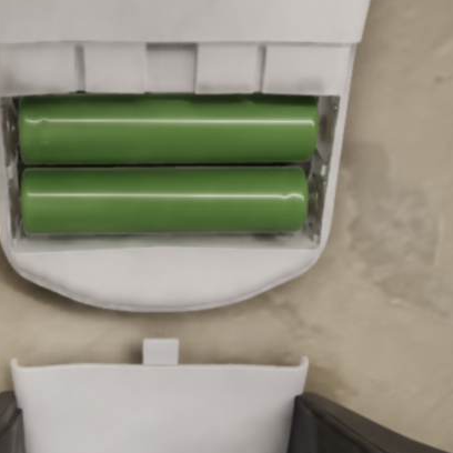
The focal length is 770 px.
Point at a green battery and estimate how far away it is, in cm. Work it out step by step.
Position in the image: (215, 201)
Edges: (18, 201), (308, 199)
Apparent size = √((308 - 18)² + (201 - 199)²) = 290 px
True size ≈ 4.4 cm
Distance = focal length · true size / apparent size = 770 · 4.4 / 290 = 11.7 cm
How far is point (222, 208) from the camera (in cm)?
11.6
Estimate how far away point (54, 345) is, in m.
0.14
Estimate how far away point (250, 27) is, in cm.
10.2
